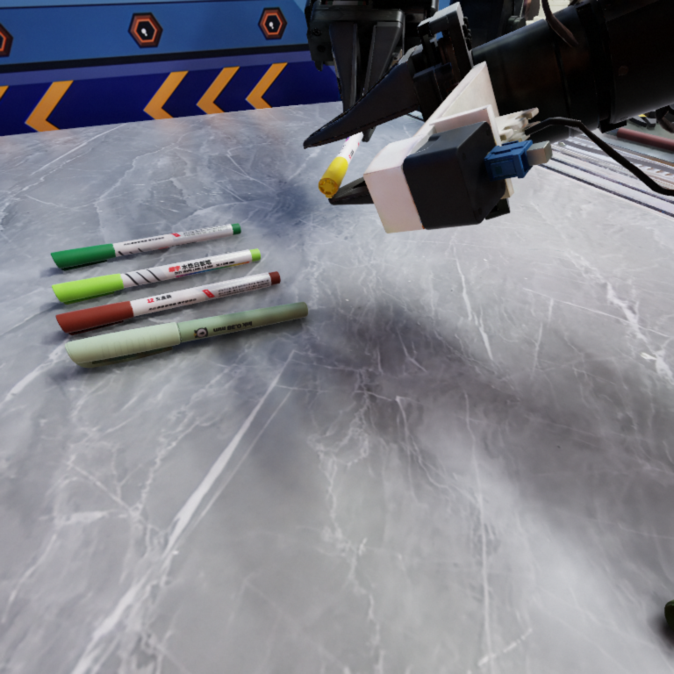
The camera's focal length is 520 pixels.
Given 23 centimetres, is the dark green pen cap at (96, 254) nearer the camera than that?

no

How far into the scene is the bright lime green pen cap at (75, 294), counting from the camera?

Close to 34.0 centimetres.

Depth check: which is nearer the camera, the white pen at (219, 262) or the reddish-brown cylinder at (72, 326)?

The reddish-brown cylinder is closest.

